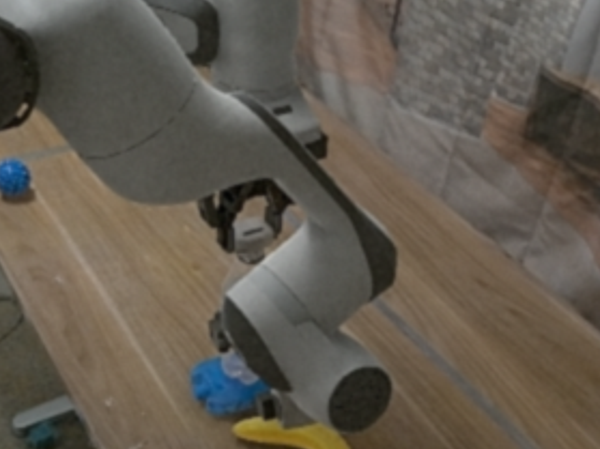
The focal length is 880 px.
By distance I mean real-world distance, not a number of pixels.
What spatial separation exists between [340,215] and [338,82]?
43.51 inches

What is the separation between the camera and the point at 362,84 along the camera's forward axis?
5.913 ft

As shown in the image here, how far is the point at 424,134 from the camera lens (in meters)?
1.650

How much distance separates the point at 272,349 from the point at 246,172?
17.7 centimetres

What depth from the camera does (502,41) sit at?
1416mm

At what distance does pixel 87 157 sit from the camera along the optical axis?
0.653m

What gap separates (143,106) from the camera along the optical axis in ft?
2.036

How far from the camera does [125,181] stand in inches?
25.85

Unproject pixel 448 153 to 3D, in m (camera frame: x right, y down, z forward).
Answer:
(0.265, -0.125, 1.583)

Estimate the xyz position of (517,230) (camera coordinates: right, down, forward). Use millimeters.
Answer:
(363, 12, 1469)

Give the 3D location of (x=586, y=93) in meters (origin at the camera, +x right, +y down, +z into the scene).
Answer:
(0.411, -0.187, 1.278)

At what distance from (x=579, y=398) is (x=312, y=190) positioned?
635 millimetres

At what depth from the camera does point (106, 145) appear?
63.2 cm

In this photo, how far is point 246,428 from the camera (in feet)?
3.558

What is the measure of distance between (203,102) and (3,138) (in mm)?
1117

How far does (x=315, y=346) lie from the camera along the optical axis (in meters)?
0.790
